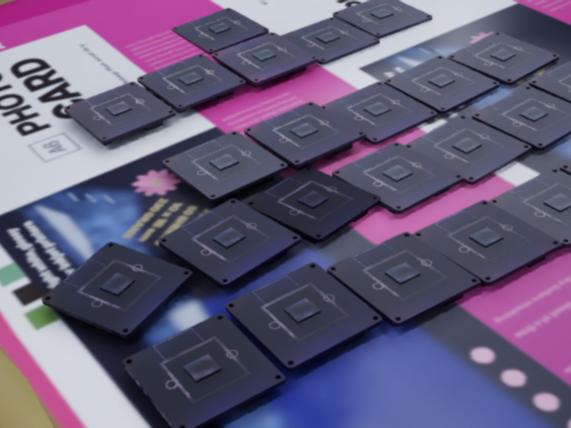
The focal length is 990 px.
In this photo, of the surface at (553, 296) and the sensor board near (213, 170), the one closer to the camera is the surface at (553, 296).
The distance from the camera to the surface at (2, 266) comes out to 36.0 centimeters.
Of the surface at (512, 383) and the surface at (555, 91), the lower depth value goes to the surface at (512, 383).
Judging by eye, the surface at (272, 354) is 30.7 centimeters from the camera.
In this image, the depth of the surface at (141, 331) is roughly 32.7 centimeters.
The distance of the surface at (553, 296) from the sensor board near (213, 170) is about 14.0 centimeters.
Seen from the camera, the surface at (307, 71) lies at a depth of 47.2 centimeters.
